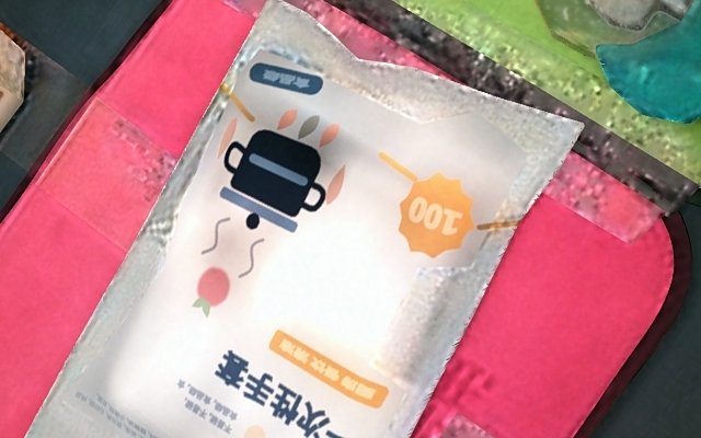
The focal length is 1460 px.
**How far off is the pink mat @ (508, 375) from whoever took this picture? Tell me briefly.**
Depth: 61.5 cm.

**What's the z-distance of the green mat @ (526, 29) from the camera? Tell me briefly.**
The camera is 65.2 cm from the green mat @ (526, 29).

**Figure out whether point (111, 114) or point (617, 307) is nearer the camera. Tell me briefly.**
The closer one is point (617, 307).

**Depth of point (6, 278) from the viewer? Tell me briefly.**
It's about 70.9 cm away.

